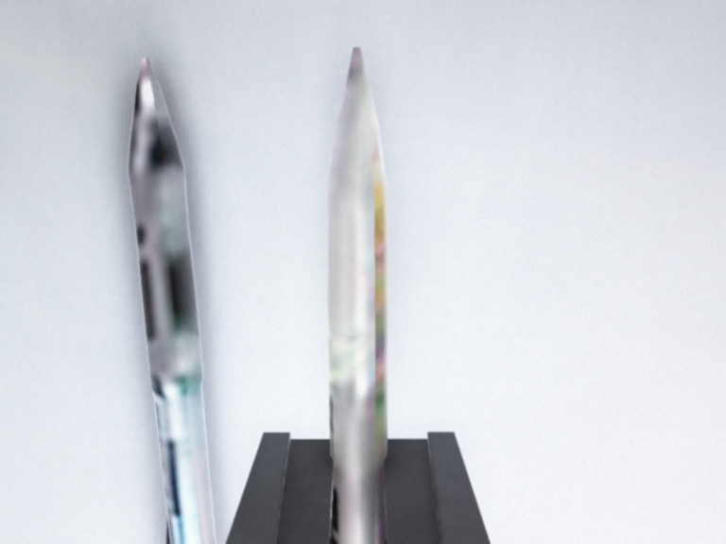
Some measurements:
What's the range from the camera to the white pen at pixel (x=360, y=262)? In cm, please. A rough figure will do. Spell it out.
twelve centimetres
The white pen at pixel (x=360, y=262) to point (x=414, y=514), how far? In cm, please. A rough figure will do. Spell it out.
four centimetres
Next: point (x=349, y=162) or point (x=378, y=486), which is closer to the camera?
point (x=349, y=162)
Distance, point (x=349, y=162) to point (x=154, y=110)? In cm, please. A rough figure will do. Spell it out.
four centimetres
